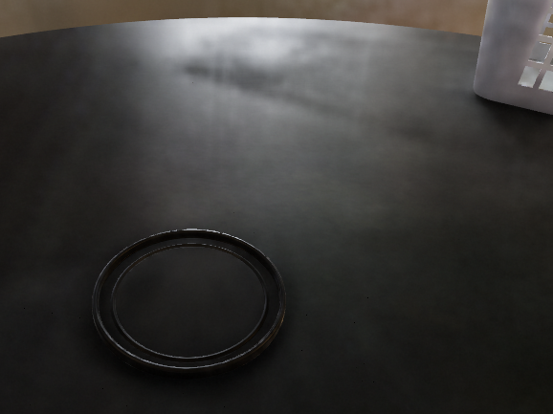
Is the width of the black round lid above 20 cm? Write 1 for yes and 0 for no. 0
